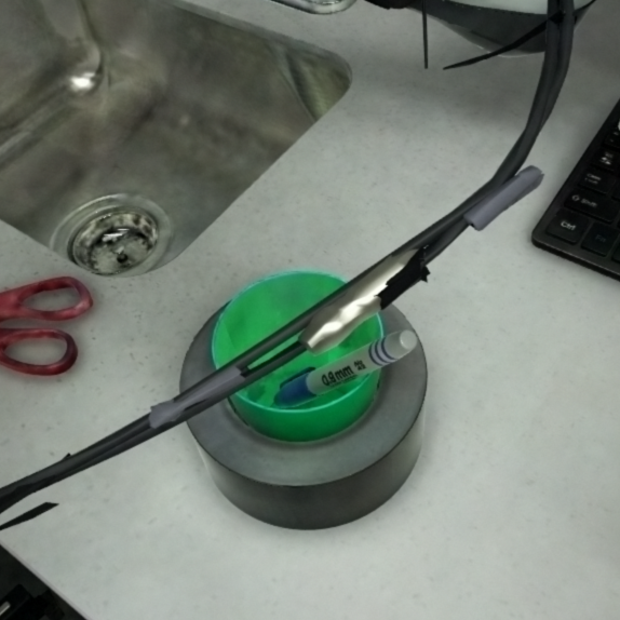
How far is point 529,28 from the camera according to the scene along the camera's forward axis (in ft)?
1.367

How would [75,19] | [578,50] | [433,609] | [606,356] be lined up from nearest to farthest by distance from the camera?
[433,609] < [606,356] < [578,50] < [75,19]

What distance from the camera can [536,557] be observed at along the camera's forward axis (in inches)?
13.93

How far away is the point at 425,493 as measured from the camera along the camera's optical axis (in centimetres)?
37.8

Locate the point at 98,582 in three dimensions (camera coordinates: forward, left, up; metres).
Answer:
(0.364, 0.101, -0.130)

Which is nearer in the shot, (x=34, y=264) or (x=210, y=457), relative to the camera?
(x=210, y=457)

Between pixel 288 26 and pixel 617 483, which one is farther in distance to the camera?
pixel 288 26

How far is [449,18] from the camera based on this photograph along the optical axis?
16.00 inches

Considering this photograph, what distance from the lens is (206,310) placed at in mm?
459

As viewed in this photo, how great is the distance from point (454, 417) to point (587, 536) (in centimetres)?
8.5

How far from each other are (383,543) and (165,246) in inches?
16.43

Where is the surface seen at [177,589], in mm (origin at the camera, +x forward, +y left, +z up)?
(359, 62, -131)

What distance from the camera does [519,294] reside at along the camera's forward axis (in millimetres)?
446

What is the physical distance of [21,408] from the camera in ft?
1.404

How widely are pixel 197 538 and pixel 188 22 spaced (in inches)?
19.80

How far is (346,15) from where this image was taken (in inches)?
24.98

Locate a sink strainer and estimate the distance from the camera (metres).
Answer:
(126,236), 0.757 metres

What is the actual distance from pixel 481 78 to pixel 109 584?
0.427 m

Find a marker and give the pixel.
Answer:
[380,349]
